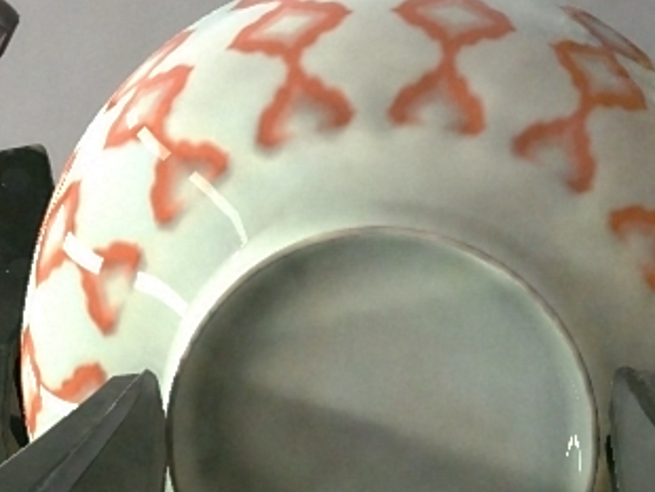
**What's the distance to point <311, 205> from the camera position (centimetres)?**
15 cm

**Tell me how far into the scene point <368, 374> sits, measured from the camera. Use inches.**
6 in

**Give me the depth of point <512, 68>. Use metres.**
0.16 m

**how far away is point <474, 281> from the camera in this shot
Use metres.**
0.15 m

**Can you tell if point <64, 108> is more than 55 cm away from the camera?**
yes

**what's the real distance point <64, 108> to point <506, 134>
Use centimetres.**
58 cm

